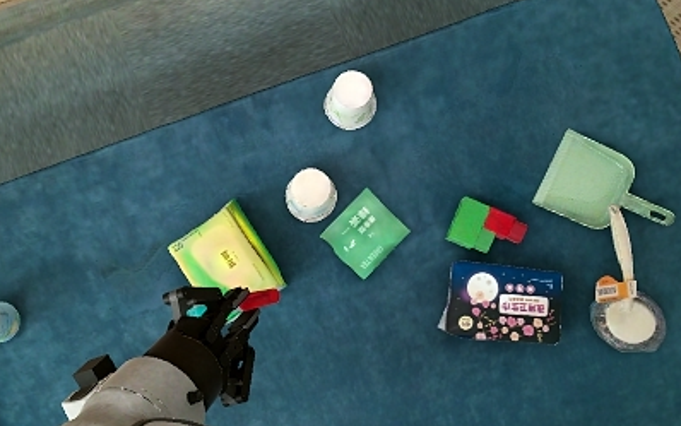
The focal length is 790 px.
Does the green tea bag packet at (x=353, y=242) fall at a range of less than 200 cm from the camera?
Yep.

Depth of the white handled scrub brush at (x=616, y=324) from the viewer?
Around 108.2 cm.

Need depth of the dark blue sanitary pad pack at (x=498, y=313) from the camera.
Around 106.5 cm.

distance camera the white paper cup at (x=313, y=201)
Around 105.2 cm.

